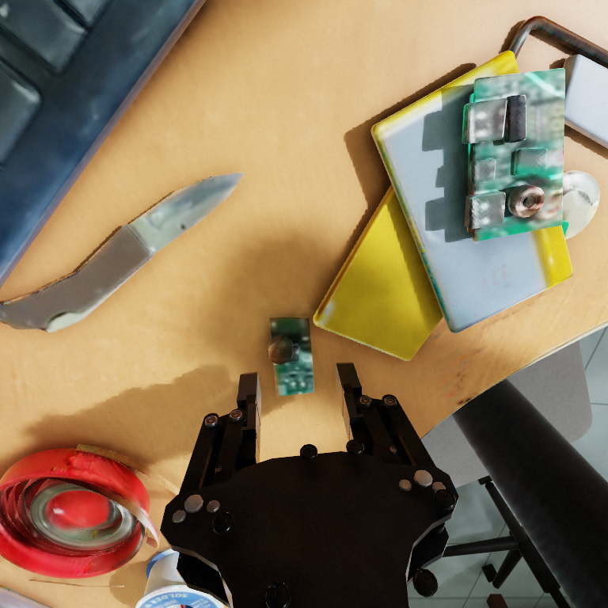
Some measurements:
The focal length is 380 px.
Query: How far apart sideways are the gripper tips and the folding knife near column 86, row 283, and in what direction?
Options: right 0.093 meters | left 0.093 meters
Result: left 0.093 meters
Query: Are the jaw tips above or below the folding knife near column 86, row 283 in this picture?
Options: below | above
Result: below
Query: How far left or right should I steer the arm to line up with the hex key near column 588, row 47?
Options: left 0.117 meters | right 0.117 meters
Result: right 0.117 meters
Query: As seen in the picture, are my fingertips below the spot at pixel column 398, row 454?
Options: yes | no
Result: no
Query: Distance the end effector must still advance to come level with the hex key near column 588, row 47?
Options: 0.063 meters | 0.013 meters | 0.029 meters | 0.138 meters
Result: 0.029 meters
